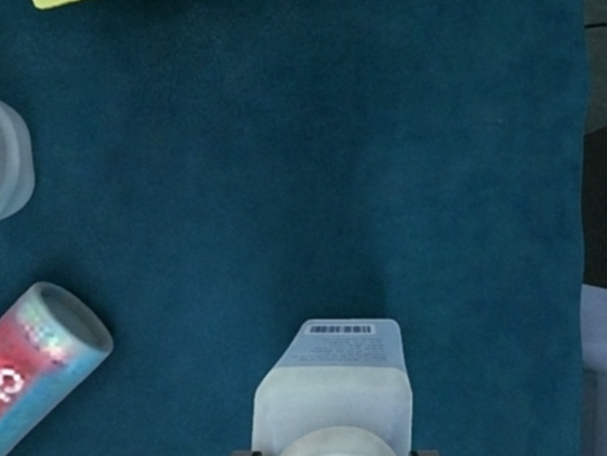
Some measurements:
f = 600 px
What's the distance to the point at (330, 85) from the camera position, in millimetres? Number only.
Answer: 288
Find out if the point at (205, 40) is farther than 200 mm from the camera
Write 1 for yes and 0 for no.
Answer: 1
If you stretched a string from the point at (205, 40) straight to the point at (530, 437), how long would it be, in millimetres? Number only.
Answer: 247
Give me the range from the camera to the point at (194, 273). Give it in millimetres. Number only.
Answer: 292
